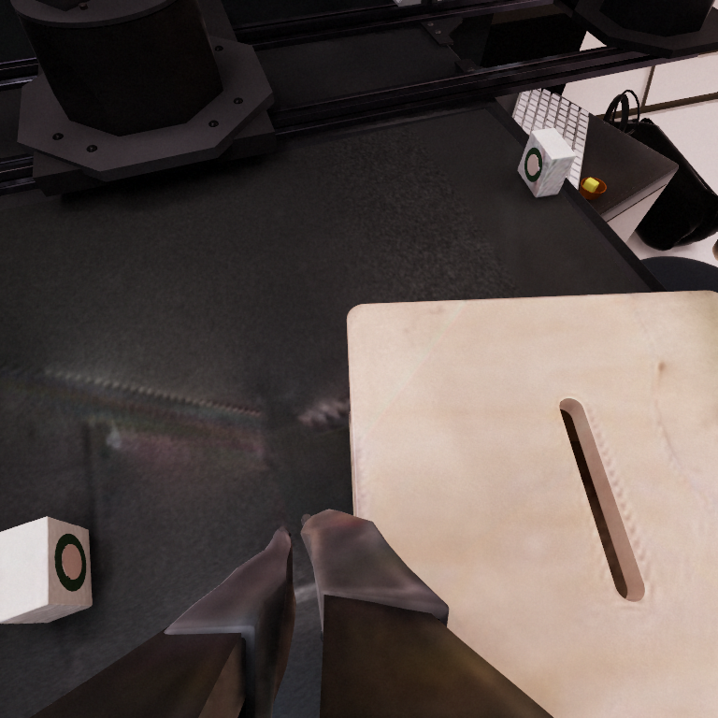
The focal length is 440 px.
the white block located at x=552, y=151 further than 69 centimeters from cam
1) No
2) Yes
1
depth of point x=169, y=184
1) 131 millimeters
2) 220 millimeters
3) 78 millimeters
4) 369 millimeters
4
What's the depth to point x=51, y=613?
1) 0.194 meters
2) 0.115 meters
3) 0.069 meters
1
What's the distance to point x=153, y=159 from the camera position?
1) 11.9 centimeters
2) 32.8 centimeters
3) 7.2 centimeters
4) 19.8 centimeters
2
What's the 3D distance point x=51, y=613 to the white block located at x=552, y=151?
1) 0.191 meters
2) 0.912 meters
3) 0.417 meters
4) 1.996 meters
3
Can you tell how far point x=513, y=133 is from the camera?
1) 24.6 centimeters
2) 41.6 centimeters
2
